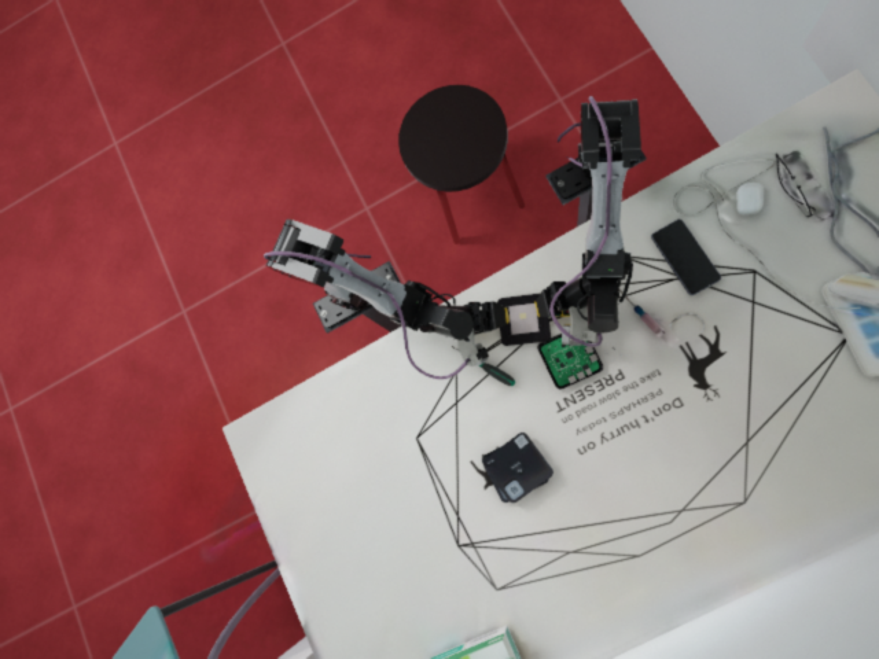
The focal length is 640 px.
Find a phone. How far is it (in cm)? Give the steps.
Location: (677, 253)
Edges: (665, 226), (706, 288)
Apparent size = sqrt((706 - 665)^2 + (288 - 226)^2) = 74 px
True size: about 15.9 cm
Depth = focal length * true size / apparent size = 640 * 15.9 / 74 = 137.5 cm
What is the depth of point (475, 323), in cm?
132.4
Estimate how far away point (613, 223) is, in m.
1.099
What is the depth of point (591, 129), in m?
1.032
